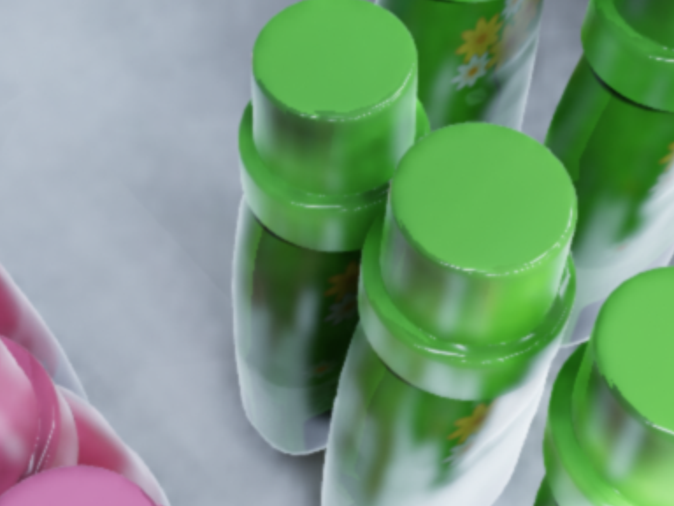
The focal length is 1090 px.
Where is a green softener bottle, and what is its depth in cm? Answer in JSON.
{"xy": [451, 220], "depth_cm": 19.3}
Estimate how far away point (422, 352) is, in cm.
20.8
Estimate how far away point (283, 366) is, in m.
0.280
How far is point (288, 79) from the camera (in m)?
0.215
